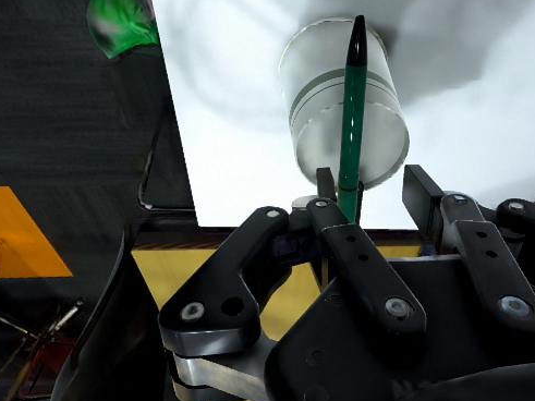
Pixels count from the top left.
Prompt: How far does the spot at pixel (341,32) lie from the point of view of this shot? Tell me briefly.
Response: About 222 mm.

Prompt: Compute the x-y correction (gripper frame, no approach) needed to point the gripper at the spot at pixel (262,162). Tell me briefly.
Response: Go 71 mm left and 44 mm down.

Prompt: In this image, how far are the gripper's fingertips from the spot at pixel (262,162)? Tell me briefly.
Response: Around 164 mm to the spot at pixel (262,162).

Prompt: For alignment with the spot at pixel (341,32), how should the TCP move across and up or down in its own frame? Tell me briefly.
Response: Shift 6 mm left and 74 mm up.

